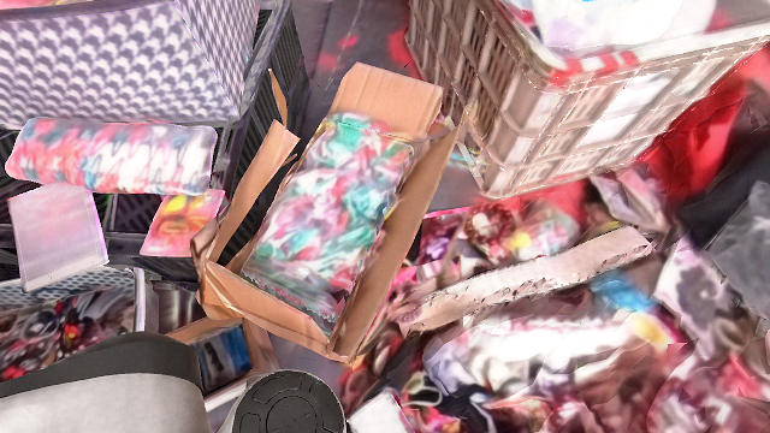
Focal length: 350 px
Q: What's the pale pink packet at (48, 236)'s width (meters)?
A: Around 0.079 m
